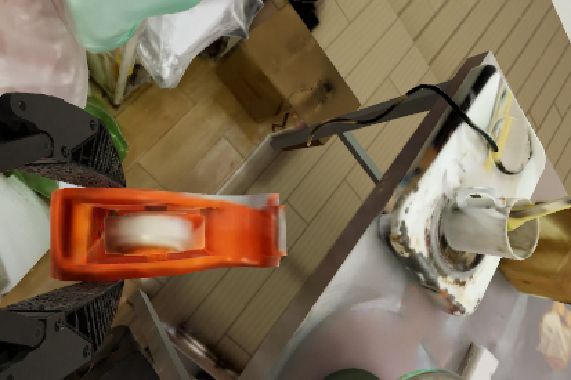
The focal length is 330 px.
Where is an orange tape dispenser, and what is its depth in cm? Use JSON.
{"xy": [112, 223], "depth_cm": 16.7}
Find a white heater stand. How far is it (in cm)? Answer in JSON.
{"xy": [420, 202], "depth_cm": 46.2}
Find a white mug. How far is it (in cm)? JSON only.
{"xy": [476, 235], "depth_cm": 44.1}
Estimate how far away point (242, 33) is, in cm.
80.1
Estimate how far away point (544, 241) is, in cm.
56.8
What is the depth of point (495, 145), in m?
0.499
